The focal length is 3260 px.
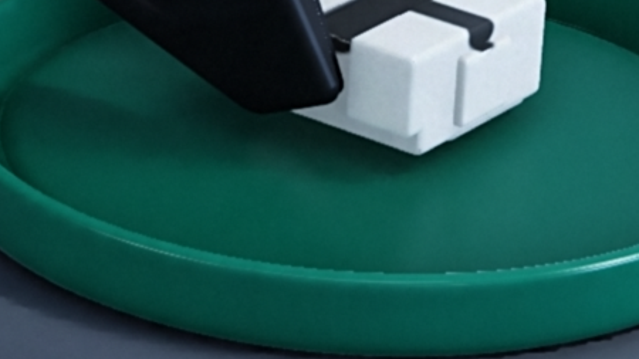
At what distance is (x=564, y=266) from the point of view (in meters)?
0.309

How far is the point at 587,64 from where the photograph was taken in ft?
1.202

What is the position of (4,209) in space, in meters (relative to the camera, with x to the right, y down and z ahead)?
(-0.031, 0.003, 0.322)

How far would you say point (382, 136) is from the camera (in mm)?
338

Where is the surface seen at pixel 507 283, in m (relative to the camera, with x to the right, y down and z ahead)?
(0.018, 0.010, 0.307)

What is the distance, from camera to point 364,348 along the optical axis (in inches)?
12.14

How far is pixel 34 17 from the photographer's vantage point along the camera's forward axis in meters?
0.367

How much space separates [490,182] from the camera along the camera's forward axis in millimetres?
337

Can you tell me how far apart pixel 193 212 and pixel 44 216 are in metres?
0.018

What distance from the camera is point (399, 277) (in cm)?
30.6

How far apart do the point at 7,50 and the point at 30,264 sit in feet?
0.158

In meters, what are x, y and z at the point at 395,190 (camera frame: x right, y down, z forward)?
(0.008, 0.001, 0.334)

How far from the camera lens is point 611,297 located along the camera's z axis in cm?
31.3

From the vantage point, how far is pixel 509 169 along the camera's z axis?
0.340 meters
